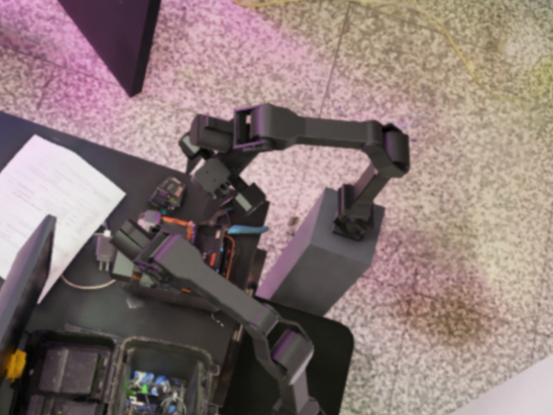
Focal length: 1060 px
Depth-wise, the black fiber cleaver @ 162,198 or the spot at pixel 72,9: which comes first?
the black fiber cleaver @ 162,198

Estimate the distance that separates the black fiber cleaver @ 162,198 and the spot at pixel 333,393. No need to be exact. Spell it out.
sixty-seven centimetres

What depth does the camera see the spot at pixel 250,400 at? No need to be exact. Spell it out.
two hundred forty-one centimetres

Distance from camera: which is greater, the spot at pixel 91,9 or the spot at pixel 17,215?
the spot at pixel 91,9

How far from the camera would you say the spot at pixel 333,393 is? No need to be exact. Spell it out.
two hundred forty-seven centimetres

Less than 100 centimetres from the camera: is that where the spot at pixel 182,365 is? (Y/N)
N

